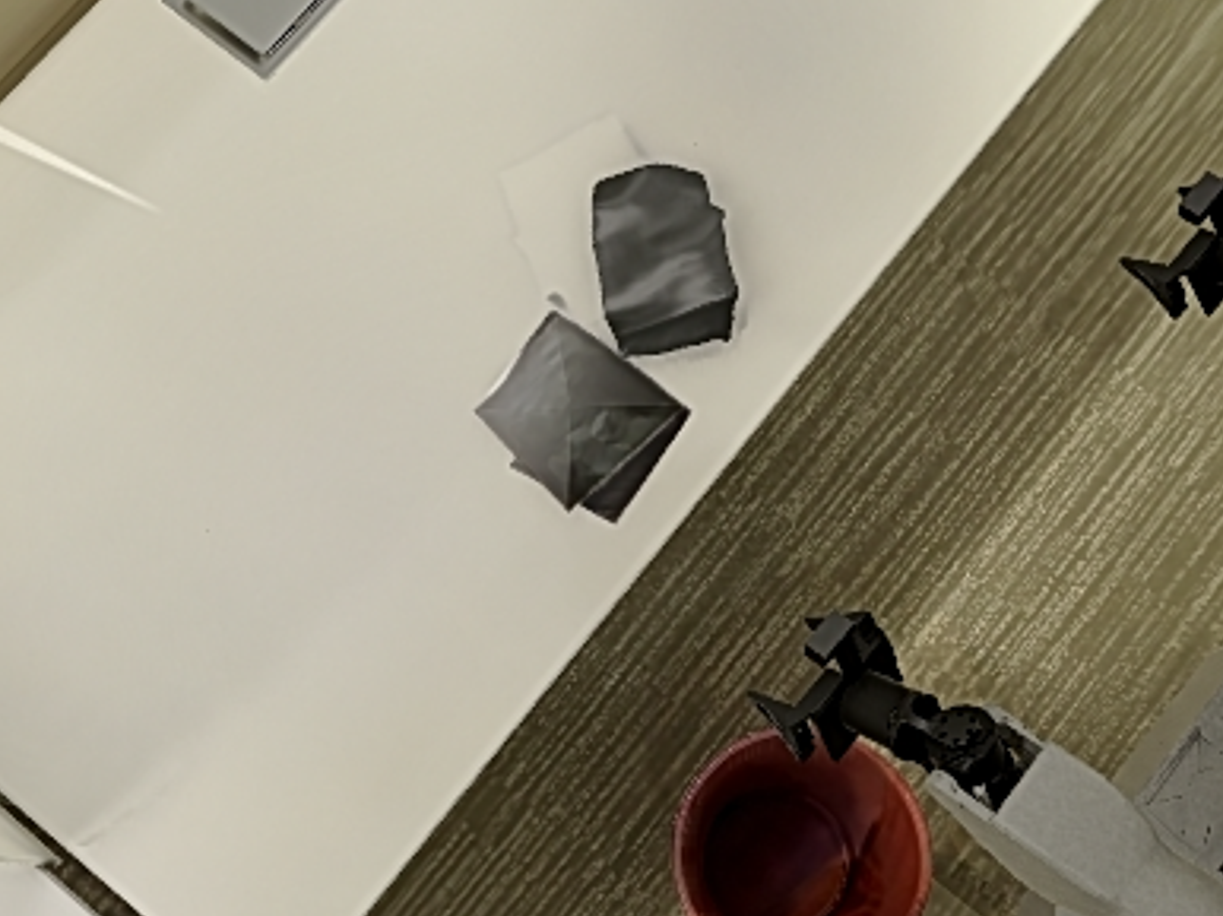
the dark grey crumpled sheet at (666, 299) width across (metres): 0.12
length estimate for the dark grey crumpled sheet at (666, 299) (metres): 0.19
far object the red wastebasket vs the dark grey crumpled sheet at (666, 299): red wastebasket
